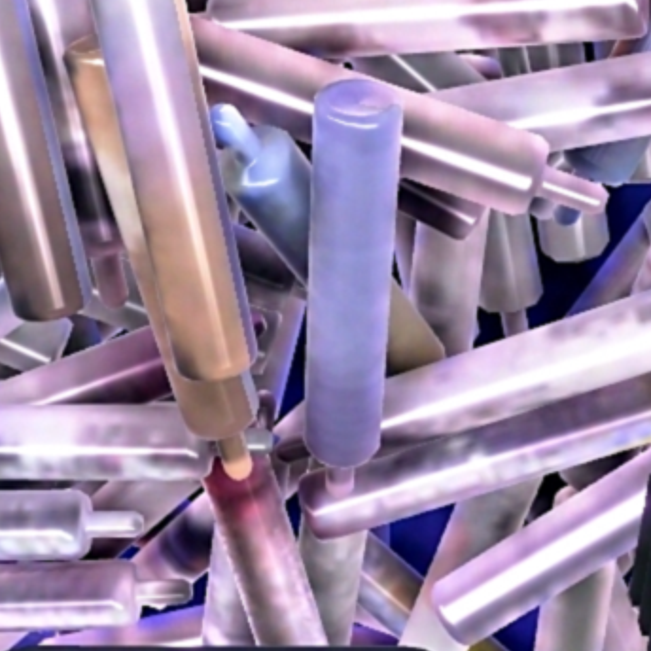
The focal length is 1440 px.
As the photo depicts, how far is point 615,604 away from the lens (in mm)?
242

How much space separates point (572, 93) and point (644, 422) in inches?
1.91

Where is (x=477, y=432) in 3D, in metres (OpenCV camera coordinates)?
(0.022, 0.015, 0.209)

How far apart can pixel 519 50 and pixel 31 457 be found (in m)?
0.09

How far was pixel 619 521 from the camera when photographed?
8.27 inches

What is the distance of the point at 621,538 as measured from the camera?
211 mm

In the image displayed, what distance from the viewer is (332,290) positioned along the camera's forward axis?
18.1 centimetres

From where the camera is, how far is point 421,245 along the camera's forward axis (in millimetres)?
220

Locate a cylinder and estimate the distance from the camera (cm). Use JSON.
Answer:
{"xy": [409, 396], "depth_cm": 20.6}

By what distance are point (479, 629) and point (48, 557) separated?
6.6cm

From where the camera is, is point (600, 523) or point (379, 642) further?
point (379, 642)

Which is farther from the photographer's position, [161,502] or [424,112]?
[161,502]

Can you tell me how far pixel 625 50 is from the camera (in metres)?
0.19

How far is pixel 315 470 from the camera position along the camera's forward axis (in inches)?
8.61

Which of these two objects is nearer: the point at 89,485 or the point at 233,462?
the point at 233,462

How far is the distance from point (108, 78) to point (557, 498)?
0.340ft

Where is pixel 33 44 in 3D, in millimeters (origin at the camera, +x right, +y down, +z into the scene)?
(-35, -34, 171)

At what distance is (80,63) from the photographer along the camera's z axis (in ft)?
0.56
